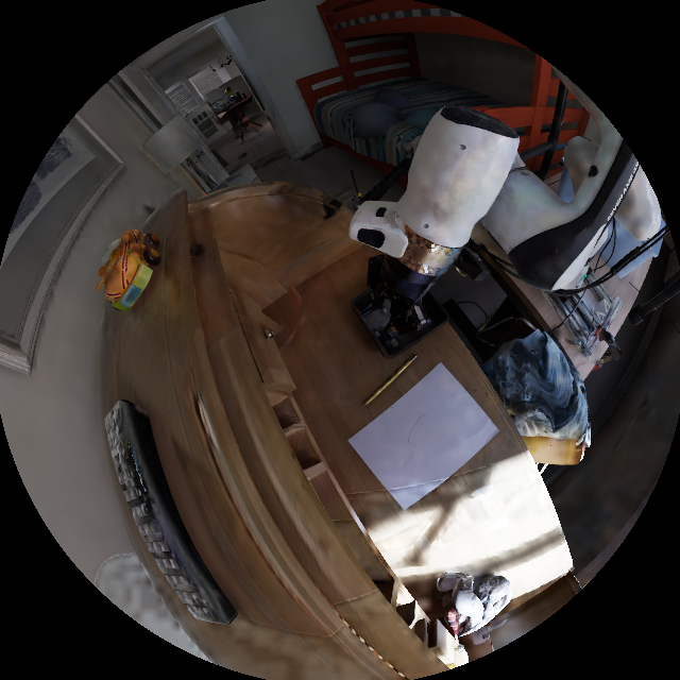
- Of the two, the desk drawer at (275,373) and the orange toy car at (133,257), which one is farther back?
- the desk drawer
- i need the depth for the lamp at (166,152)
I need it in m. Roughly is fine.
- 0.68 m
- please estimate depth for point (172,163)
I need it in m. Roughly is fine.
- 0.75 m
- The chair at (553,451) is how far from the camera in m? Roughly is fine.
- 0.41 m
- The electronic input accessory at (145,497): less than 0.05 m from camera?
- no
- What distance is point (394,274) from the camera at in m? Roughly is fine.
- 0.28 m
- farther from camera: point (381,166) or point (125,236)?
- point (381,166)
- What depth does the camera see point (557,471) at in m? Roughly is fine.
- 0.78 m
